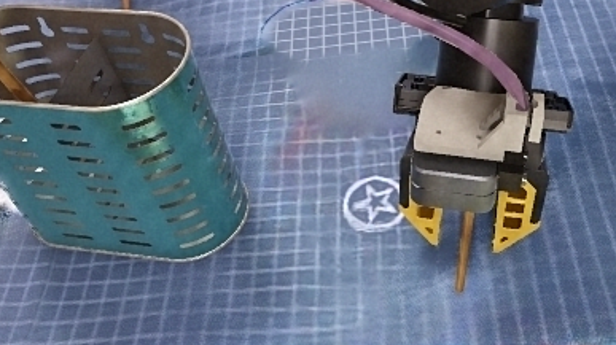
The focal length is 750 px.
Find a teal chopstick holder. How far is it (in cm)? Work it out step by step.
Location: (164, 199)
Edge pixels: (33, 4), (128, 257)
Size in the image = √((128 − 33)² + (257 − 4)²) = 270 px
True size ≈ 16.7 cm
Depth = focal length × true size ÷ size in the image = 750 × 16.7 ÷ 270 = 46.4 cm
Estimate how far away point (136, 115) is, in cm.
38.6
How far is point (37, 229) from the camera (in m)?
0.50
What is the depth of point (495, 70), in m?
0.33
